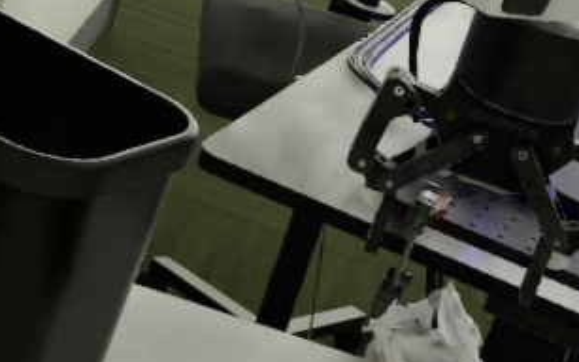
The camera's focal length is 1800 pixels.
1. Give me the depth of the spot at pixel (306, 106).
around 1.67 meters
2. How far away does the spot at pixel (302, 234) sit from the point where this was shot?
around 2.68 meters
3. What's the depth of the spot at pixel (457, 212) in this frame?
around 1.51 meters
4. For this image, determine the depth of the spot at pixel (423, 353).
around 1.01 meters
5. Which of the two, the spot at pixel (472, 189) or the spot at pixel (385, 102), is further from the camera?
the spot at pixel (472, 189)
